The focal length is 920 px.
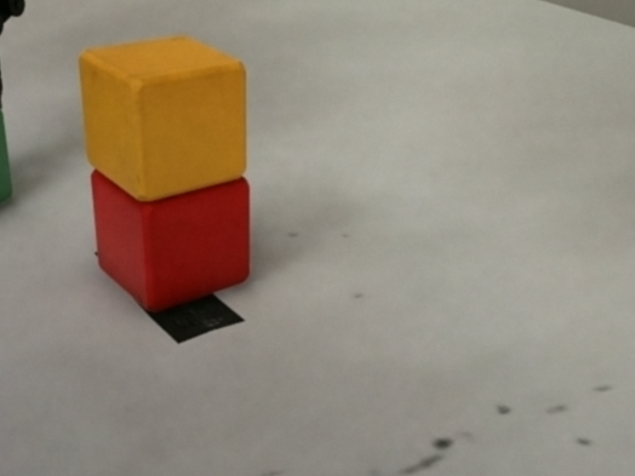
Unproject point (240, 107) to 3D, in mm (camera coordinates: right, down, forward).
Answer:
(-30, -50, 356)

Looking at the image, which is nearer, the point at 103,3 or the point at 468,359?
the point at 468,359

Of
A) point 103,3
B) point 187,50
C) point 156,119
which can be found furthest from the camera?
point 103,3

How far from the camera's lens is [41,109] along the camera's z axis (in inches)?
22.72

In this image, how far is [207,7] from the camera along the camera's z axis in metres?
0.83

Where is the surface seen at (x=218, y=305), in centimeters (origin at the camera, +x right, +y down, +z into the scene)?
(-4.0, 2.7, 37.6)

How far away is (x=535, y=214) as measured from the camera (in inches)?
18.19

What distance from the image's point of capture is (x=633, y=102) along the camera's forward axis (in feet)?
2.06

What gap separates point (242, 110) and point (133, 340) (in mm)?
97

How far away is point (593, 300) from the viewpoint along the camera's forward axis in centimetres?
38.8

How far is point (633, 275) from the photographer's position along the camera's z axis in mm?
408

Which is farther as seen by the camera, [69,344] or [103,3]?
[103,3]

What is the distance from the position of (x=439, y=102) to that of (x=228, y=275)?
281 millimetres

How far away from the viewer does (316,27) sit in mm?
782

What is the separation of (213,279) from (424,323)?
0.09 m

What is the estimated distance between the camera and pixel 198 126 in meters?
0.35

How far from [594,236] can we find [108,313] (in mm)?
230
